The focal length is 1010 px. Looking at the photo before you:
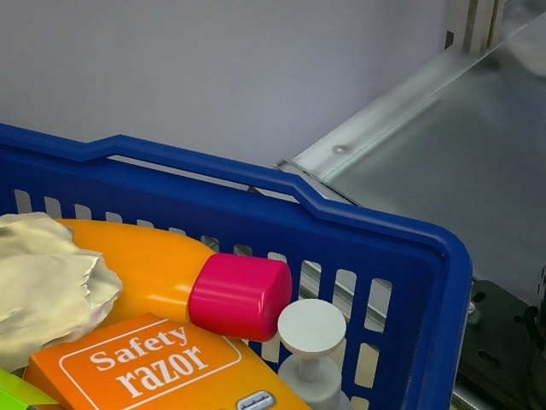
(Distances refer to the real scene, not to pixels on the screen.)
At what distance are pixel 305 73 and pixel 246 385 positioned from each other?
37.7 centimetres

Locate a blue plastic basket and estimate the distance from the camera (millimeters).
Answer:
(102, 184), 526 millimeters

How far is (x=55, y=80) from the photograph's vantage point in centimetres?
59.3

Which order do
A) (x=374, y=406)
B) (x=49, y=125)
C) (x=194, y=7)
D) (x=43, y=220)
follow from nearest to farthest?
1. (x=43, y=220)
2. (x=374, y=406)
3. (x=49, y=125)
4. (x=194, y=7)

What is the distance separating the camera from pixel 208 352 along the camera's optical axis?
477 millimetres

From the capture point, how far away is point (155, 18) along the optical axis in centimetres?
63.1

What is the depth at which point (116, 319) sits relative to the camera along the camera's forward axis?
491 mm

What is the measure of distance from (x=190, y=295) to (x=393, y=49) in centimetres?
45.4

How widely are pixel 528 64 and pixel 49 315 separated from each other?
593 millimetres

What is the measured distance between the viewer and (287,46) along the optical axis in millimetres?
754

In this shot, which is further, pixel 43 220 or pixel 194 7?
pixel 194 7

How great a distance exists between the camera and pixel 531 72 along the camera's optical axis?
2.957ft

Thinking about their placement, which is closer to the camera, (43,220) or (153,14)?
(43,220)

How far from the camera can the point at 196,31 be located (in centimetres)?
66.7

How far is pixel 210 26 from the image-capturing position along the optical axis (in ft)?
2.216

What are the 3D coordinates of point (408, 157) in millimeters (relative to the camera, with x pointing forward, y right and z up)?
(823, 110, 39)

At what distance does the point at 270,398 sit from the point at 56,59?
246 mm

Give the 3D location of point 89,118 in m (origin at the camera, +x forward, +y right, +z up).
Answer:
(0.631, -0.116, 0.054)
